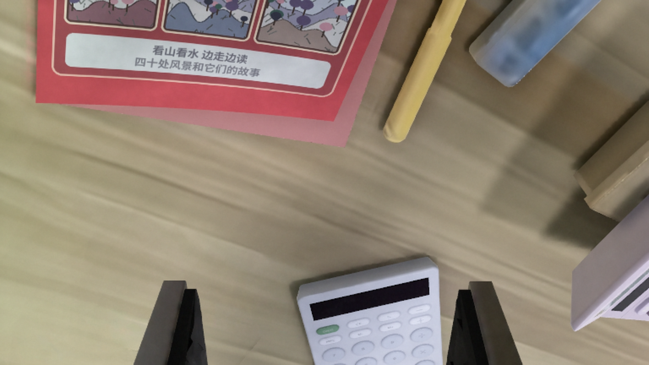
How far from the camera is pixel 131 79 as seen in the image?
31.3 cm

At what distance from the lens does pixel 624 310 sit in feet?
1.267

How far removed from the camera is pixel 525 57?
1.090 ft

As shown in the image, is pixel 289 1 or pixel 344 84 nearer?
pixel 289 1

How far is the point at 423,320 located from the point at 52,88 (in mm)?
269

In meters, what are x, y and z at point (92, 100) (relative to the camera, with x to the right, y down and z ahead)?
(-0.106, -0.038, 0.317)

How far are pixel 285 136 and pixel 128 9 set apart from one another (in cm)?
9.9

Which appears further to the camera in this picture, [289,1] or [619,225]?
[619,225]

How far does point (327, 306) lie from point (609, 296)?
0.164 m

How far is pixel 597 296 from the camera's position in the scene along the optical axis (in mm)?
343

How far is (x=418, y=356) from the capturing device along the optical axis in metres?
0.478

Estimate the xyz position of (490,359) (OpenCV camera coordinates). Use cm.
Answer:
(2.6, 2.8, 11.0)

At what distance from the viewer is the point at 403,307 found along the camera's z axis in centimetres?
44.0

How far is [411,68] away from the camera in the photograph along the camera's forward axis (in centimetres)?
33.4

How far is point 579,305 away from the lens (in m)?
0.358

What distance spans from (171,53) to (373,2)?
0.092 m

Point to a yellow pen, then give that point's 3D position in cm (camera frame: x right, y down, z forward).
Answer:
(410, 98), at (4.2, -4.1, 33.8)

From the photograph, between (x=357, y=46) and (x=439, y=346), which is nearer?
(x=357, y=46)
